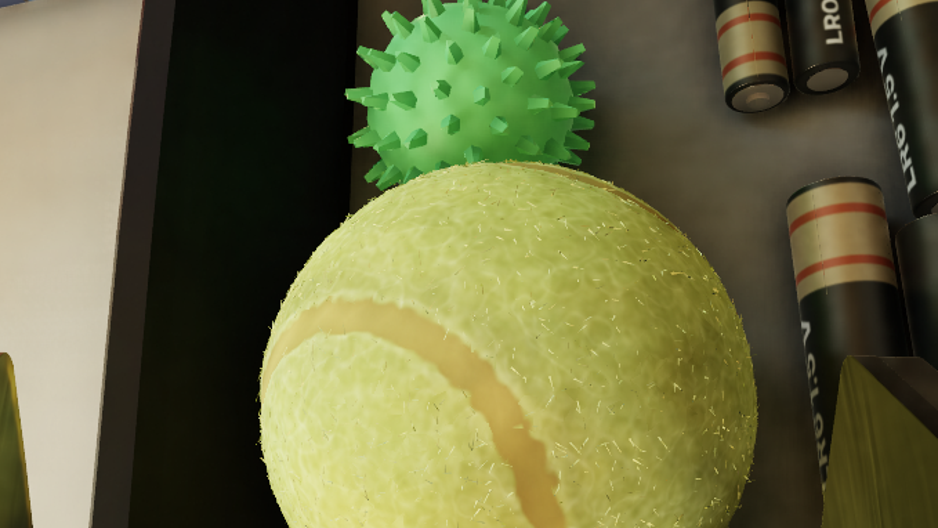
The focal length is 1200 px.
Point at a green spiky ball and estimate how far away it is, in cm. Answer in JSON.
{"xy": [462, 91], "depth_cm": 17.4}
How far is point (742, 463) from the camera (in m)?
0.143
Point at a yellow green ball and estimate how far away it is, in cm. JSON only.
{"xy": [527, 442], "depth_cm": 12.7}
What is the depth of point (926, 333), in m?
0.169
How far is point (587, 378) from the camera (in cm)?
12.8
